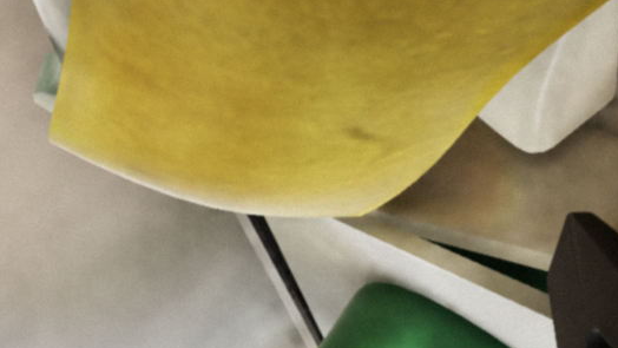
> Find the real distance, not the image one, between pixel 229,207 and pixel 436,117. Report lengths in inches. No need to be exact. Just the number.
2
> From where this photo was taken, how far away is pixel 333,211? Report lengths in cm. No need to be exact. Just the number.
17
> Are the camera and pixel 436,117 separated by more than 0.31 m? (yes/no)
no
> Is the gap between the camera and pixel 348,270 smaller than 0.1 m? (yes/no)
no
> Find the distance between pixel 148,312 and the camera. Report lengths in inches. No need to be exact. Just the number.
9
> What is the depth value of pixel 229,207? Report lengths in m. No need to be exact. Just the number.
0.17
